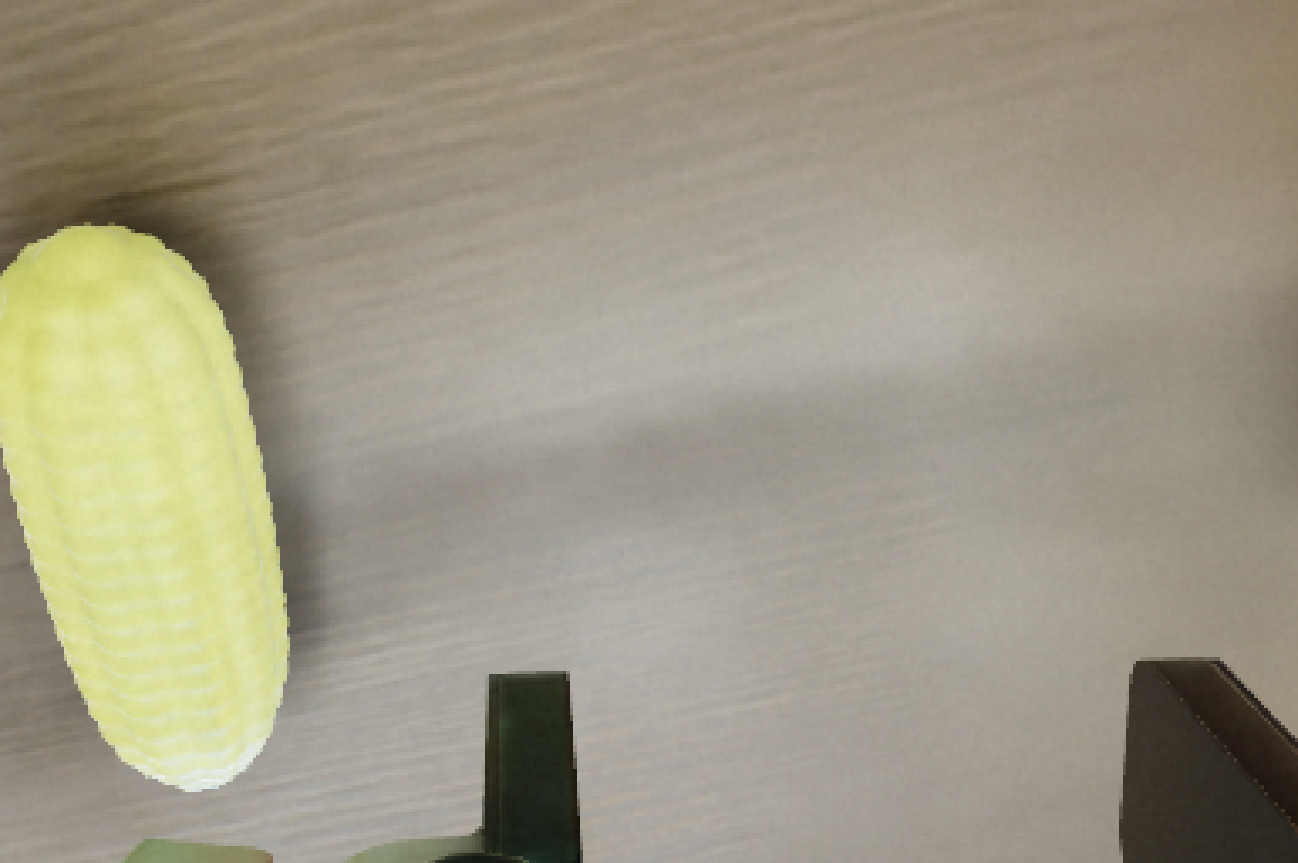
1. Can you tell whether the yellow corn @ 89,453 is broader than 2 centimetres? True or false?
True.
2. Estimate the distance from the camera to the yellow corn @ 89,453.
About 21.6 centimetres.
